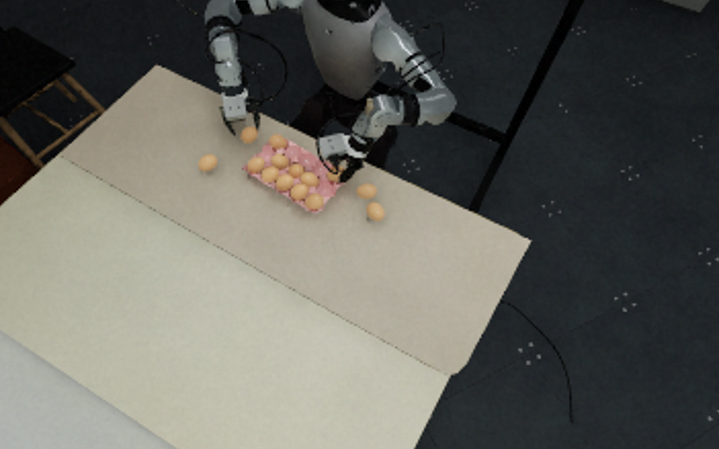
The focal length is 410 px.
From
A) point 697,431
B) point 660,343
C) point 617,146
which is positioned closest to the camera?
point 697,431

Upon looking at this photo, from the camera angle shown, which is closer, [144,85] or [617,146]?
[144,85]

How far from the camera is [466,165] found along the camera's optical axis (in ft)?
6.783

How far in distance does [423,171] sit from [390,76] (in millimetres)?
678

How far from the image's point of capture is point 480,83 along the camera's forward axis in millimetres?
2334

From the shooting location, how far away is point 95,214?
101.2cm

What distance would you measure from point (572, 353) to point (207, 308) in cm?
142.6

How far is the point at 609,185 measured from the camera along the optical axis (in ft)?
6.619

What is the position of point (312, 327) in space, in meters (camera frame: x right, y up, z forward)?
(-0.100, -0.215, 0.892)

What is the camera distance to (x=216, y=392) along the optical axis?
2.735 ft

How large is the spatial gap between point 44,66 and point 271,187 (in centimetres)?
140.9

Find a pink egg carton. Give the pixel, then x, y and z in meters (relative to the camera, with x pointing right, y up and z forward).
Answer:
[312,165], at (-0.123, 0.158, 1.076)

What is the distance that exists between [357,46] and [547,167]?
1.481 metres

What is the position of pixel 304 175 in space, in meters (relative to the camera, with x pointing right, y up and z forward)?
(-0.135, 0.123, 1.006)

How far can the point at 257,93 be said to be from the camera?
228.1cm

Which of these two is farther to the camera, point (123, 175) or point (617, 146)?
point (617, 146)

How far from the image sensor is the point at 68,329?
88.8 centimetres

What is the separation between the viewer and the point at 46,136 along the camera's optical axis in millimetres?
2130
